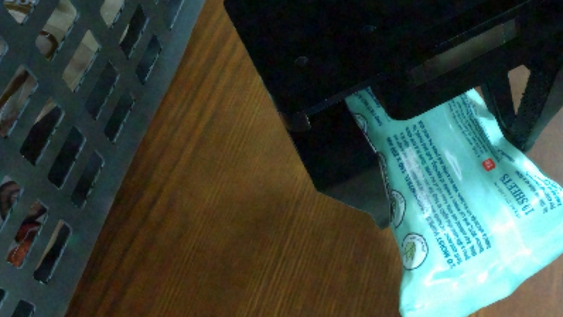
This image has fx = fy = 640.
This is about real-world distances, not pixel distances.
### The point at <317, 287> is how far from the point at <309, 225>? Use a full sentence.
Taking depth into account, the point at <309, 225> and the point at <317, 287> are 3.3 centimeters apart.

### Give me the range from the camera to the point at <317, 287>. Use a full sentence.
The point at <317, 287> appears at a camera distance of 31.2 centimeters.

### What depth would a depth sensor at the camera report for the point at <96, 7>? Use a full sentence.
Along the camera's viewing axis, the point at <96, 7> is 28.8 centimeters out.

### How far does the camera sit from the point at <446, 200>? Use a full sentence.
The distance from the camera to the point at <446, 200> is 22.7 centimeters.

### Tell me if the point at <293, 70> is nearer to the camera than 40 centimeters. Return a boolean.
True

